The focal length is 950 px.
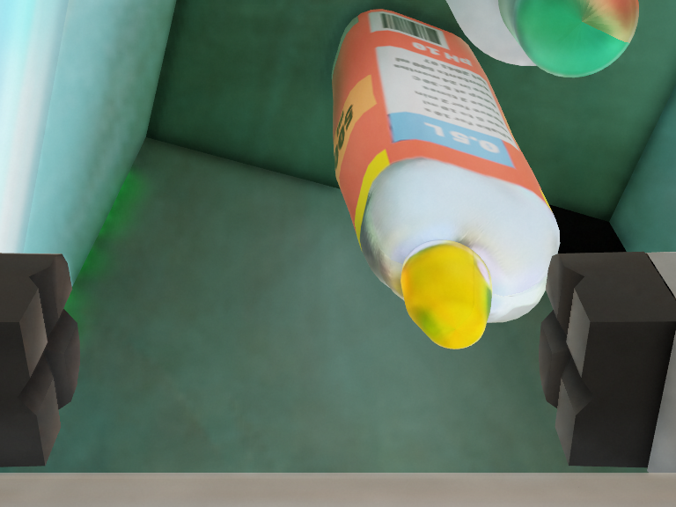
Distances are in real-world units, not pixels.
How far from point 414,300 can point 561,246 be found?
24.0 centimetres

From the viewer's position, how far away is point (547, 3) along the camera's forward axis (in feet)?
0.954

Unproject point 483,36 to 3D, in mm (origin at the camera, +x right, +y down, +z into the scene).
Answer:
(54, -81, 355)

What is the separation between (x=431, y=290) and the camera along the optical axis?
311mm

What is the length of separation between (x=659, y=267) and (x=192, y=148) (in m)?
0.465

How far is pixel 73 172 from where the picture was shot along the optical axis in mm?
318

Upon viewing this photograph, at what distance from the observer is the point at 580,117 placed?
0.541 meters

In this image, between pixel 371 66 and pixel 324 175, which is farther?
pixel 324 175

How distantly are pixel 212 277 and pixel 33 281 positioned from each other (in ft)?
1.118

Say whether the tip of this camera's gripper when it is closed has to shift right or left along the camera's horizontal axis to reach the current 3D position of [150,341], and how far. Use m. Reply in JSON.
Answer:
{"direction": "left", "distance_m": 0.072}

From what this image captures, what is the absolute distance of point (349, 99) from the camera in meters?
0.426

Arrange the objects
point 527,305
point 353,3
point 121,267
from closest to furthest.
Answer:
point 527,305
point 121,267
point 353,3

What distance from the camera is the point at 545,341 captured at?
0.109 meters

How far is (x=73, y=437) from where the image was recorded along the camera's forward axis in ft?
1.037

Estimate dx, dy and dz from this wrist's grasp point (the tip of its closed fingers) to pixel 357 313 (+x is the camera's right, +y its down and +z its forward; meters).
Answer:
(0.013, 0.023, 0.335)

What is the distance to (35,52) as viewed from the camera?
6.81 inches

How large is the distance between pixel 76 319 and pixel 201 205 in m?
0.130

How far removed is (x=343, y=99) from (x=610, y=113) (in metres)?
0.181

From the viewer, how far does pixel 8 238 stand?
0.633 feet

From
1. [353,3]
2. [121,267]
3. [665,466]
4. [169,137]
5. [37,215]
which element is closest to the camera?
[665,466]

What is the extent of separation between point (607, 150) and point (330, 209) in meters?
0.164

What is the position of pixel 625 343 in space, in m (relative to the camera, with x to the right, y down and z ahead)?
(0.028, 0.009, 0.092)

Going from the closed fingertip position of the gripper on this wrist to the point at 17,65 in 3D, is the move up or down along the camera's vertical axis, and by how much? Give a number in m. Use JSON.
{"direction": "up", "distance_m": 0.040}

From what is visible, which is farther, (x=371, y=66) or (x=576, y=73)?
(x=371, y=66)

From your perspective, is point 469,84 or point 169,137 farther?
point 169,137

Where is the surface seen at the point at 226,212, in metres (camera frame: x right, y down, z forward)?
(-0.058, -0.021, 0.495)

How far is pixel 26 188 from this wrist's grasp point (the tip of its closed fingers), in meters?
0.108
